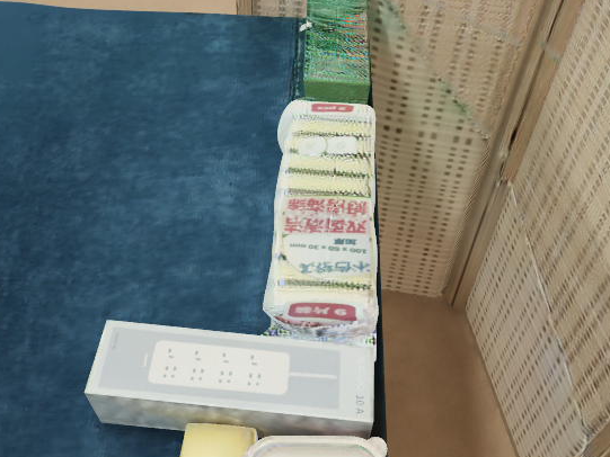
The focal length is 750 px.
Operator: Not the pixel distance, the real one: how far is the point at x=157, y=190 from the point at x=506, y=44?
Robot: 21.9 inches
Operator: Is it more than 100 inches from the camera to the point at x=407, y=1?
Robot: no
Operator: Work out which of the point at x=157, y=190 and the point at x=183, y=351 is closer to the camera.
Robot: the point at x=183, y=351
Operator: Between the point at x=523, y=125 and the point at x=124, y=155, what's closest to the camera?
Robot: the point at x=124, y=155
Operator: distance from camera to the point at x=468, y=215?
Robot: 58.1 inches
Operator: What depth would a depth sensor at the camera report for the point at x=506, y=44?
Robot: 43.3 inches
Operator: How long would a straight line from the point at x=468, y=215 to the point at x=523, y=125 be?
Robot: 11.2 inches
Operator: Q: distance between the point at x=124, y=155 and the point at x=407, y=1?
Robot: 18.2 inches
